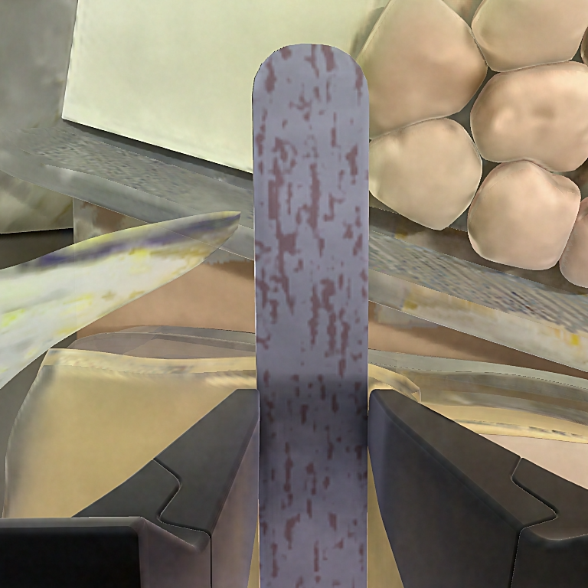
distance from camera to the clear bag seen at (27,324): 15.2 cm
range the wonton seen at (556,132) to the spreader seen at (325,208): 9.4 cm
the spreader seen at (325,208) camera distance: 10.5 cm
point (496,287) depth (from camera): 18.4 cm
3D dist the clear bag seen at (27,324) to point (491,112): 13.6 cm
